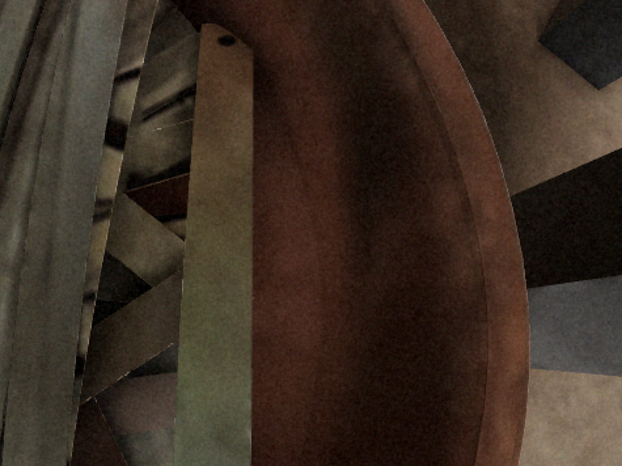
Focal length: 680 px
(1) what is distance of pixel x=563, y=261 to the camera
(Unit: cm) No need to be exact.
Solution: approximately 51 cm
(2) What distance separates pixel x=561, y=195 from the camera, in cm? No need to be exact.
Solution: approximately 60 cm
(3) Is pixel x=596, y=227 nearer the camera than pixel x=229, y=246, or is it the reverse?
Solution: pixel x=229, y=246
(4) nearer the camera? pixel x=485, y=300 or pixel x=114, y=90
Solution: pixel x=485, y=300
